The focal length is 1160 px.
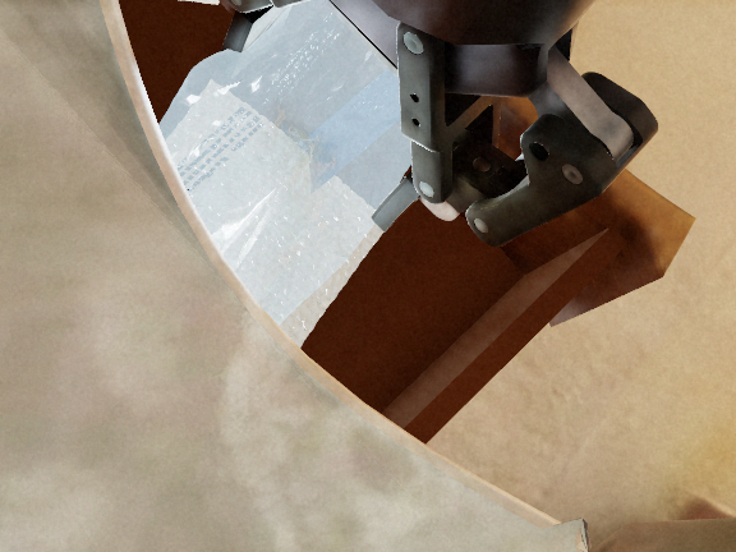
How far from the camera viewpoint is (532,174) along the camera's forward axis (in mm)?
287

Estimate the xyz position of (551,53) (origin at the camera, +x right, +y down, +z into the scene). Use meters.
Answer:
(0.044, -0.053, 0.276)

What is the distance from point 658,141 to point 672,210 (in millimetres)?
512

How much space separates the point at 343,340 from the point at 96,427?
0.253 m

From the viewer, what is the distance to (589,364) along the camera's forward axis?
0.809 metres

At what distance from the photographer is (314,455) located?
6.93 inches

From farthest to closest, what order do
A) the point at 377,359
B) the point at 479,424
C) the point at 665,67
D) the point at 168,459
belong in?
the point at 665,67 > the point at 479,424 > the point at 377,359 > the point at 168,459

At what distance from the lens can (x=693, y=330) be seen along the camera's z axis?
2.754ft

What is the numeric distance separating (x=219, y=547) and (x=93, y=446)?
2.3 centimetres

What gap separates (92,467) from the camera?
16.6 cm

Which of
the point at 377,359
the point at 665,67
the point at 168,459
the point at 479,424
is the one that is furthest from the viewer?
the point at 665,67

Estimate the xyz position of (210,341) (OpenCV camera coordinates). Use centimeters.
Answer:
(-2.4, 1.0, 17.5)

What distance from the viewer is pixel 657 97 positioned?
2.876ft

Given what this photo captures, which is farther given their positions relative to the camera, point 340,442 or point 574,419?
point 574,419

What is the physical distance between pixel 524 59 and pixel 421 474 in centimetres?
12.1

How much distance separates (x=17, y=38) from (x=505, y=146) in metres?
0.233

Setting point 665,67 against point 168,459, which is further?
point 665,67

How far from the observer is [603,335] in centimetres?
81.8

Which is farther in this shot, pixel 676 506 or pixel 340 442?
pixel 676 506

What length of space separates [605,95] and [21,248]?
0.161 m

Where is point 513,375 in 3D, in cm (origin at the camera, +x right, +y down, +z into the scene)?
(9.9, 6.8, 79.1)

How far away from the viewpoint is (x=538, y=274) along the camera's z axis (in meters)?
0.417

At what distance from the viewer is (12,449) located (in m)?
0.164
